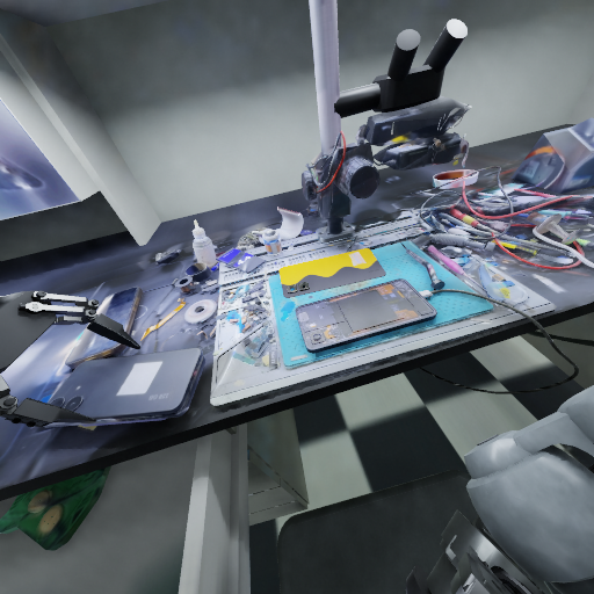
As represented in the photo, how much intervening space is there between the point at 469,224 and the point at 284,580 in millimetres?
883

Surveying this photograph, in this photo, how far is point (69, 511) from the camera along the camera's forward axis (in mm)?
296

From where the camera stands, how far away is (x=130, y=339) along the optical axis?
28.5cm

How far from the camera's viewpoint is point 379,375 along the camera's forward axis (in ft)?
0.832

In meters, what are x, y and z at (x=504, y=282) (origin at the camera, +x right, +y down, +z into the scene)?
(0.270, -0.019, 0.293)

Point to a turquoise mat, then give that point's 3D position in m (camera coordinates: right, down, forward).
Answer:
(446,301), at (0.190, 0.005, 0.287)

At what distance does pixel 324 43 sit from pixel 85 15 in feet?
1.876

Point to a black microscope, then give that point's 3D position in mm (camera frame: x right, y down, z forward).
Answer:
(398, 122), at (144, -247, 319)

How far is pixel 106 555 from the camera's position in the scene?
26.7 cm

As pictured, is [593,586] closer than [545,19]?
Yes

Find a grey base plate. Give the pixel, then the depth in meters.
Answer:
[384, 232], 0.433 meters

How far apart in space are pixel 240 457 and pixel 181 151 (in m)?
0.756

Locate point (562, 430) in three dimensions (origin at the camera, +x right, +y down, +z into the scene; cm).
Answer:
(20.8, 10.5, 17.7)

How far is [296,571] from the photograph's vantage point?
538mm

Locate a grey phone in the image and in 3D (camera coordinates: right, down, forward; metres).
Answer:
[104,379], at (-0.229, 0.099, 0.268)

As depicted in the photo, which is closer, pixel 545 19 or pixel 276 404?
pixel 276 404

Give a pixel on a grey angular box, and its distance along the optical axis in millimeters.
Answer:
(569, 157), 429 millimeters

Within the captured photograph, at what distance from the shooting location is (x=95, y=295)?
0.467 m

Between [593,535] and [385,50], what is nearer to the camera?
[593,535]

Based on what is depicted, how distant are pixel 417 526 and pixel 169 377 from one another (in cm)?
71.9

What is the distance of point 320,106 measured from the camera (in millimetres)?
310

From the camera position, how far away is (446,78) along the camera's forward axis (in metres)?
0.645
